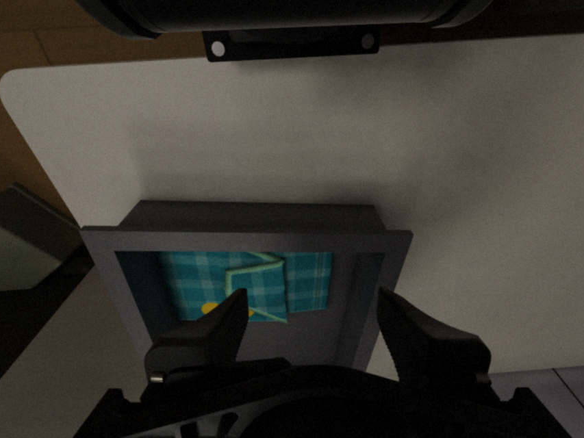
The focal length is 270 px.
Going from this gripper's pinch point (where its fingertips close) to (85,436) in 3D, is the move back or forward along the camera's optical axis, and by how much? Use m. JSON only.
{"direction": "back", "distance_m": 0.086}

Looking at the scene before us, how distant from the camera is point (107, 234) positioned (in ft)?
0.79

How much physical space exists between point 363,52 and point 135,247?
0.25m

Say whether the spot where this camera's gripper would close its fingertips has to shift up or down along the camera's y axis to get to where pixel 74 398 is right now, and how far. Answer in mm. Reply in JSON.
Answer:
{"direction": "down", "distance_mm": 382}

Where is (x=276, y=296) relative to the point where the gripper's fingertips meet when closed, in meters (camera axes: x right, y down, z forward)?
(-0.034, 0.048, 0.183)

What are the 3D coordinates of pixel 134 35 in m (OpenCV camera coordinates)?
(-0.039, -0.046, 0.070)

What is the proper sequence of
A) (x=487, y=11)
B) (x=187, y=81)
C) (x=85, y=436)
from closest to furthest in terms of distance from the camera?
(x=85, y=436) → (x=187, y=81) → (x=487, y=11)

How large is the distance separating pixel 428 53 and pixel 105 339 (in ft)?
3.31

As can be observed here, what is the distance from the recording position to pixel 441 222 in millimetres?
340

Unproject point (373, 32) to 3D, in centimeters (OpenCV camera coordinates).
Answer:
(5.7, -13.1, 19.0)

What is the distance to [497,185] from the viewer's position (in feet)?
1.03

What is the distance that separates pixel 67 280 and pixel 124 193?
1183 millimetres

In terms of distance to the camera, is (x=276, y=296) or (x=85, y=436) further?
(x=276, y=296)

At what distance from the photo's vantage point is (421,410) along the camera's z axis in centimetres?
8.3

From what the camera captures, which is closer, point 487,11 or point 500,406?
point 500,406

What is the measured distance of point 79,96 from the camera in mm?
253

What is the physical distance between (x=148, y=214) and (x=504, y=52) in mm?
371

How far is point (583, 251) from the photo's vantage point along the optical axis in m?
0.38

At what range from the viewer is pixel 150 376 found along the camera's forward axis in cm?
10.8

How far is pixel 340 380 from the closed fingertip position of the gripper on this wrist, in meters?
0.10

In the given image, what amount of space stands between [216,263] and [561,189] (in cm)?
42.6

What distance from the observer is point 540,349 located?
515 mm

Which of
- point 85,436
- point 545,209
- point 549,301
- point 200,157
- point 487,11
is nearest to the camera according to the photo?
point 85,436

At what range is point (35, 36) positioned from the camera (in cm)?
84.8

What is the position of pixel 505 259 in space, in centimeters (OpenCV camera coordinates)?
(30.5, 5.8, 37.9)

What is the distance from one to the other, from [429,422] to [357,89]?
0.25 m
